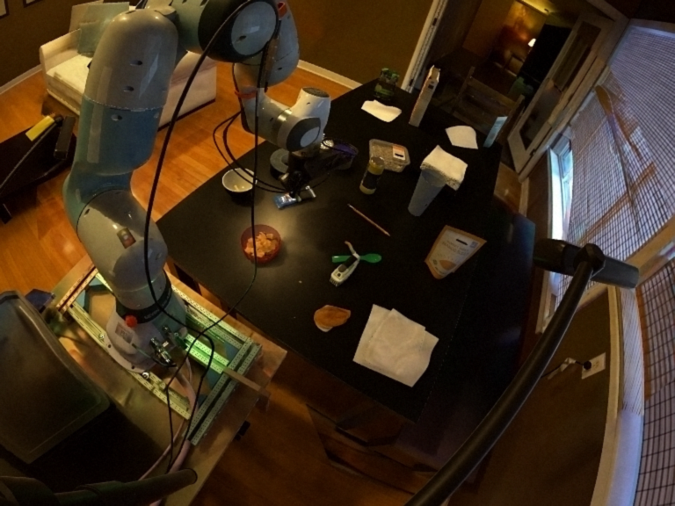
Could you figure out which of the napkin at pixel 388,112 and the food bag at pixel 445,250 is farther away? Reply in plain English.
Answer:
Farther: the napkin
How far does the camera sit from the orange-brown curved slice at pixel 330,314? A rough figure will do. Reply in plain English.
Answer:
About 84 cm.
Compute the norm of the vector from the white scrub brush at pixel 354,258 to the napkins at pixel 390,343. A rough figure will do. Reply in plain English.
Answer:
~26 cm
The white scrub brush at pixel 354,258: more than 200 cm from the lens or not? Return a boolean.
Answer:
false
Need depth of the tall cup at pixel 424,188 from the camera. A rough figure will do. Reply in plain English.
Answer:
It's 104 cm away.
